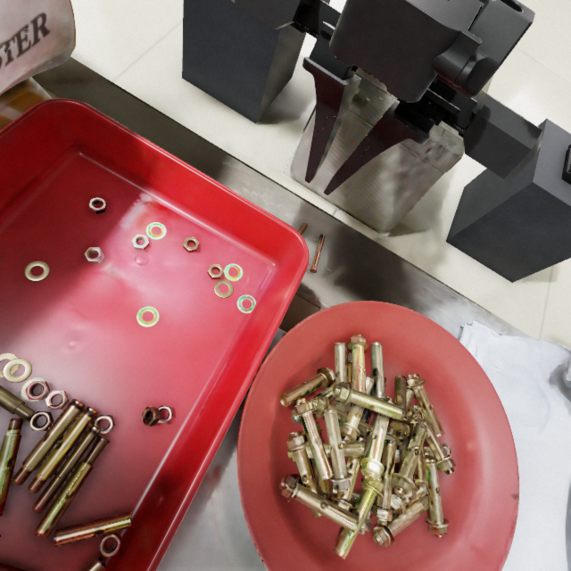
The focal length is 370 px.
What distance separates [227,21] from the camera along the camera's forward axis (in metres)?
0.49

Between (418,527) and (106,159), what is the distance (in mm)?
390

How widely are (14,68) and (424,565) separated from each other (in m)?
0.44

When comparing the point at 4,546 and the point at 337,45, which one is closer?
the point at 337,45

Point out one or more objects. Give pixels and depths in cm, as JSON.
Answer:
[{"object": "stud", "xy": [82, 447], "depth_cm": 24.0}, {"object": "whole bolt", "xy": [327, 376], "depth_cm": 29.2}]

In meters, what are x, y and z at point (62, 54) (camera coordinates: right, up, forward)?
(-0.172, 0.177, 0.283)

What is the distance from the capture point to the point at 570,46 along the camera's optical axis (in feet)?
3.31

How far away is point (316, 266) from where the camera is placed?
45.5cm

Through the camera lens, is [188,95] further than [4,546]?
Yes

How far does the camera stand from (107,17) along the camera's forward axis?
611 millimetres

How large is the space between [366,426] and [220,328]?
0.14m

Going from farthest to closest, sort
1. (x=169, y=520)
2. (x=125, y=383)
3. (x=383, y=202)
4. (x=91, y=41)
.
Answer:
(x=91, y=41)
(x=383, y=202)
(x=125, y=383)
(x=169, y=520)

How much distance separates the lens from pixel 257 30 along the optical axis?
483 millimetres

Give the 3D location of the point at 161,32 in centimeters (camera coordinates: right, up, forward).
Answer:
(-21.3, 43.2, 63.0)

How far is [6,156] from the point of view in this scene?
0.878ft

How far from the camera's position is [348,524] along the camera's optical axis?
9.24 inches

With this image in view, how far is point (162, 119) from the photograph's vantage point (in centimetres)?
47.9

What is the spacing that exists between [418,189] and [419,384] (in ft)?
0.97
